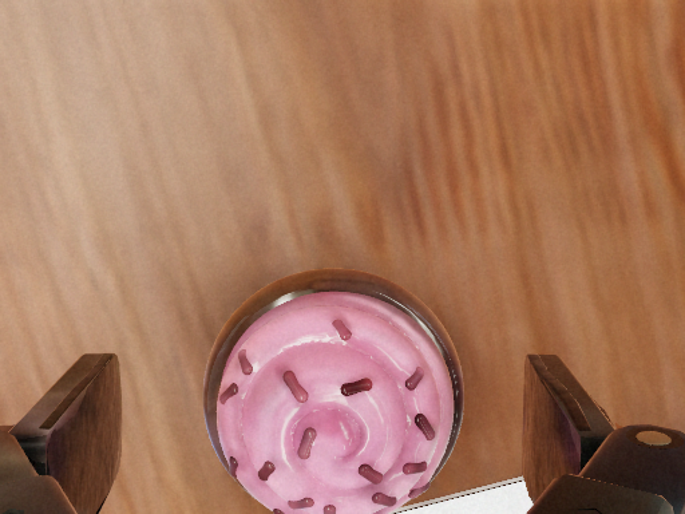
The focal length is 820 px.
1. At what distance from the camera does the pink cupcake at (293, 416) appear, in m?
0.136
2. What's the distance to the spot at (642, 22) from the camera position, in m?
0.171
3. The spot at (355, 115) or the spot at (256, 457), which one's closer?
spot at (256, 457)
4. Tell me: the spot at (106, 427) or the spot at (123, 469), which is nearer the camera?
spot at (106, 427)
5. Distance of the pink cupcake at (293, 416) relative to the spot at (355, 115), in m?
0.069
